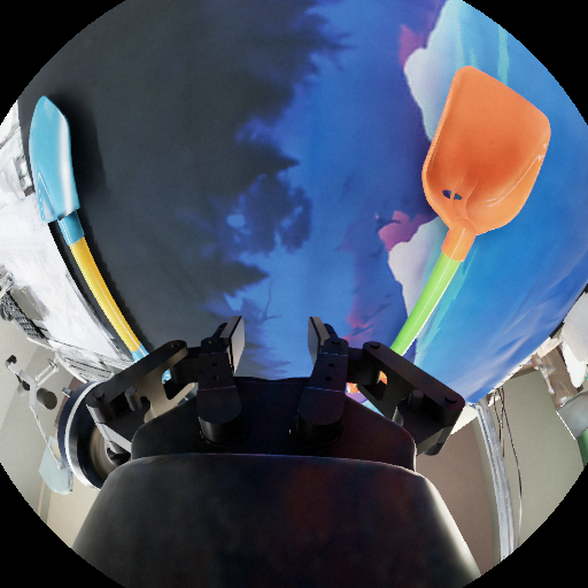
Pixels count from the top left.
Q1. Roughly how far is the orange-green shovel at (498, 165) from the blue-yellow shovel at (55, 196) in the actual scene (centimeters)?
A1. Roughly 34.9 cm in a straight line.

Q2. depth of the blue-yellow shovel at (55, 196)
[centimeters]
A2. It's 10.9 cm away.

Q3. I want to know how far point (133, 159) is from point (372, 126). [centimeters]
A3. That's roughly 17.4 cm.

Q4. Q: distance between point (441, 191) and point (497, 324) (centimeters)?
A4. Just about 25.2 cm.

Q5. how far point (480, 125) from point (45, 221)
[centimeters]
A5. Just about 35.8 cm.

